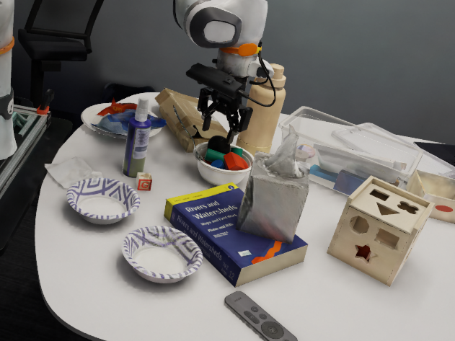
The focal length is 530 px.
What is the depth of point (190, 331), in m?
0.868
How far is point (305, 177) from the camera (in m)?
1.025
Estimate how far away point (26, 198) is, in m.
1.099
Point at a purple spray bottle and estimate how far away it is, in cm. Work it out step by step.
Position in the image: (138, 138)
Opposite edges: (126, 144), (147, 147)
Span in pixels = √((147 − 126)² + (147 − 144)²) = 21 px
True span ≈ 5.0 cm
Depth = focal length × true span / span in pixels = 530 × 5.0 / 21 = 126.2 cm
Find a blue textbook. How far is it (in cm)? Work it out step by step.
Position in the image: (200, 221)
Opposite edges: (197, 191), (277, 271)
Span in pixels = √((277 − 197)² + (271 − 191)²) = 113 px
True span ≈ 24.5 cm
Depth = focal length × true span / span in pixels = 530 × 24.5 / 113 = 114.9 cm
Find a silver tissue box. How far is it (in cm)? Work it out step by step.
Position in the image: (285, 200)
Opposite edges: (245, 188), (304, 205)
Span in pixels = √((304 − 245)² + (205 − 188)²) = 61 px
True span ≈ 11.4 cm
Depth = focal length × true span / span in pixels = 530 × 11.4 / 61 = 99.0 cm
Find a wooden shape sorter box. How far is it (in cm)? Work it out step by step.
Position in the image: (377, 220)
Opposite edges: (357, 269), (398, 187)
Span in pixels = √((398 − 357)² + (269 − 187)²) = 92 px
True span ≈ 19.7 cm
Depth = focal length × true span / span in pixels = 530 × 19.7 / 92 = 113.5 cm
